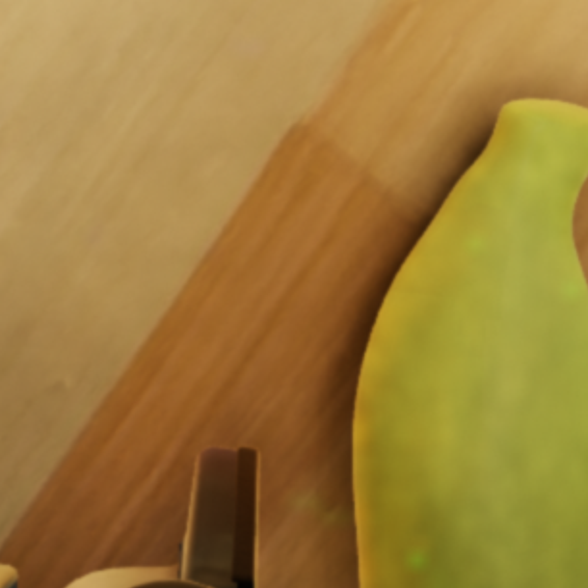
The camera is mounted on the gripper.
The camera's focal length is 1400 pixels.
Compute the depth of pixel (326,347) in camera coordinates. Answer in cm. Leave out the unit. 17.6
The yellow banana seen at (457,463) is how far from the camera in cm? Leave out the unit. 15.3
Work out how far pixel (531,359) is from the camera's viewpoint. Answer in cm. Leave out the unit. 15.4
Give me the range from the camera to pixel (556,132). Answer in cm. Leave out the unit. 16.0
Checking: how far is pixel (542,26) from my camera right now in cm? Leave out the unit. 17.2
